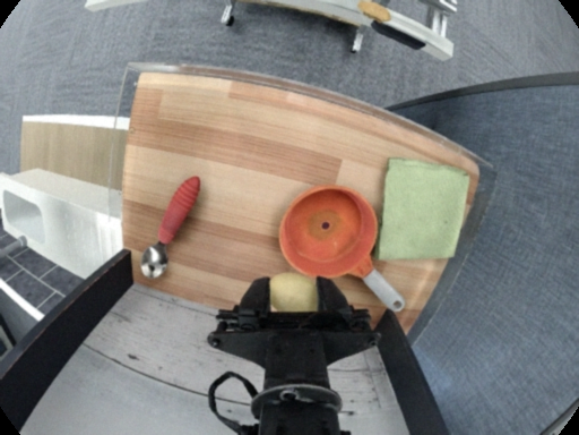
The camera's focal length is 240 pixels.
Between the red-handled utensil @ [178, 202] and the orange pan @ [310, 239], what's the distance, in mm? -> 131 mm
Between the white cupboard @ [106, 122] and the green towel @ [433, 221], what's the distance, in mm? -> 486 mm
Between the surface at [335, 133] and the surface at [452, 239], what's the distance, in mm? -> 174 mm
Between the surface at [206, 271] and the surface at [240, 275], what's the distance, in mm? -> 38 mm
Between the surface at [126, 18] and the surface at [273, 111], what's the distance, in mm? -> 1066 mm
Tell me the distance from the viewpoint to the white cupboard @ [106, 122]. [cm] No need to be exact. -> 29 cm
